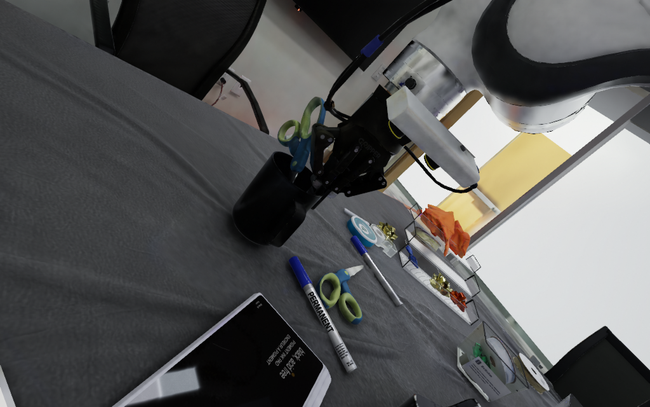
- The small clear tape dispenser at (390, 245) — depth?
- The small clear tape dispenser at (390, 245) sits about 32.0 inches away.
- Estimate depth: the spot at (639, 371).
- It's 56.3 inches away.
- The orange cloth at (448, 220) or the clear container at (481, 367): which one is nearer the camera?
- The nearer one is the clear container.
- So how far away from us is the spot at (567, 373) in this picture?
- The spot at (567, 373) sits about 59.0 inches away.
